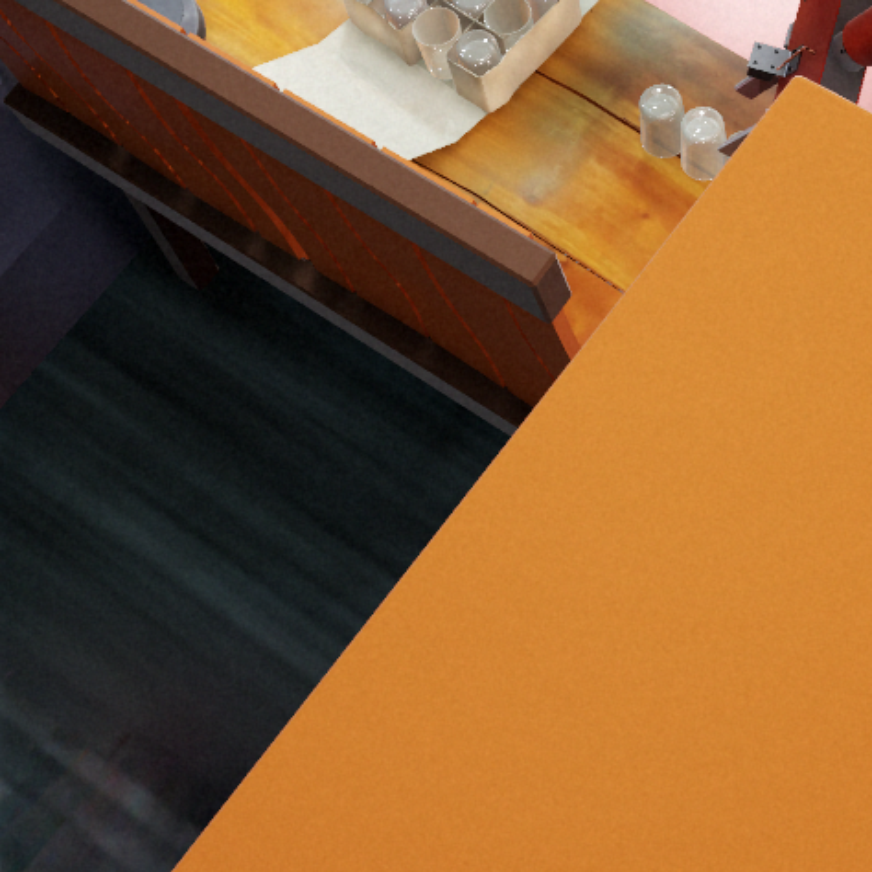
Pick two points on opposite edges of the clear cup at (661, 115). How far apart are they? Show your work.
Physical span ≈ 7.6 cm
Opposite edges: (661, 84), (661, 157)
Apparent span = 157 − 84 = 73 px
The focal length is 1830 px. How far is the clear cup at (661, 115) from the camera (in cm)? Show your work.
Depth = focal length × physical span ÷ apparent span = 1830 × 7.6 ÷ 73 = 190.5 cm
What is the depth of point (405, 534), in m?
2.182
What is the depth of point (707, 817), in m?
0.877
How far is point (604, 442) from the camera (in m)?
0.963
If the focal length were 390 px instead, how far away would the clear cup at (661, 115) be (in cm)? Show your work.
Depth = focal length × physical span ÷ apparent span = 390 × 7.6 ÷ 73 = 40.6 cm
